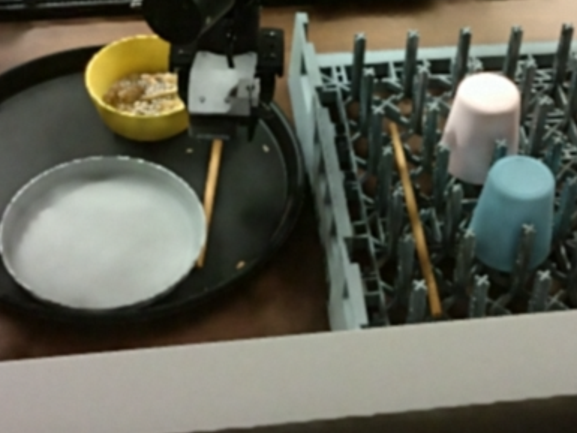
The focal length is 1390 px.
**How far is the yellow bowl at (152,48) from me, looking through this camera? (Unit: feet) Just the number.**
4.6

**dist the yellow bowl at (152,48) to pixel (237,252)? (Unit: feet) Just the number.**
0.9

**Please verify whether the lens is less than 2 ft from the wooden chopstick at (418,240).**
no

